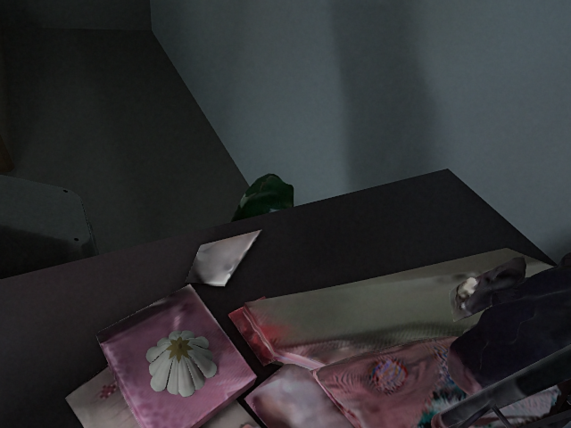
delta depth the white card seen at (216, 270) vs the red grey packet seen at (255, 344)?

66 mm

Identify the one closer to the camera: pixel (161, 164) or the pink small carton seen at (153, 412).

the pink small carton seen at (153, 412)

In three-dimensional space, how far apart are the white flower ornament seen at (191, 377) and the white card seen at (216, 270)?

146 mm

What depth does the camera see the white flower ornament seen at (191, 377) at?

312 mm

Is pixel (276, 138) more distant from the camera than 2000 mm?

no

